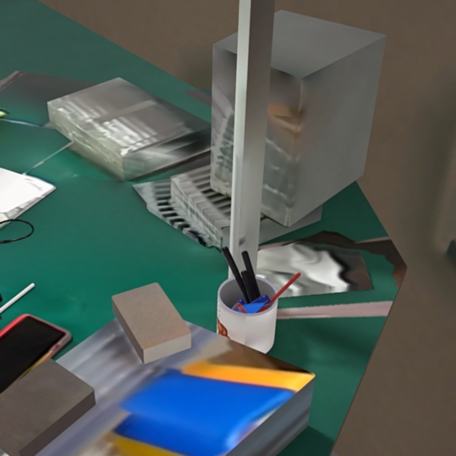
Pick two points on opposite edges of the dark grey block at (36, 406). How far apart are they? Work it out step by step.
Physical span ≈ 7.5 cm
Edge pixels: (16, 382), (60, 434)
Span in pixels = √((60 - 16)² + (434 - 382)²) = 68 px
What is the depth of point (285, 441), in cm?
83.4
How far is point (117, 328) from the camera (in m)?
0.868
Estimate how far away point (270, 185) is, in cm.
109.0
